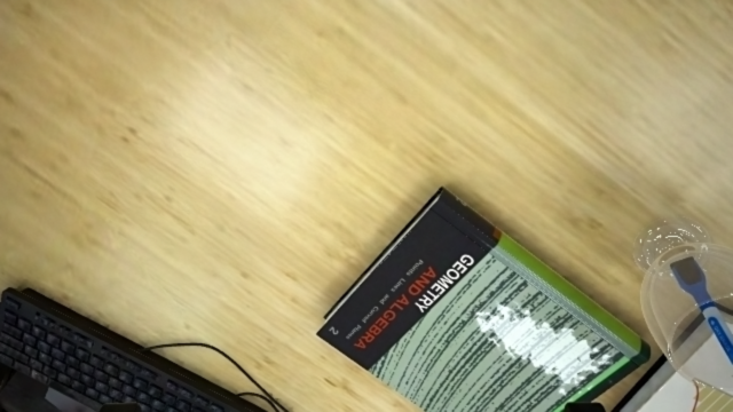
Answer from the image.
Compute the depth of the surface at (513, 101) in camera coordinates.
Roughly 460 millimetres
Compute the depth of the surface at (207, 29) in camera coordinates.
Roughly 486 millimetres
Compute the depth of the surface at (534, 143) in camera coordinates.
Roughly 471 millimetres
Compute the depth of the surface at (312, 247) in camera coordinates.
Roughly 555 millimetres
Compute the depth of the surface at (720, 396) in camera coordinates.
Roughly 499 millimetres
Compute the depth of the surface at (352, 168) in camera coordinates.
Roughly 513 millimetres
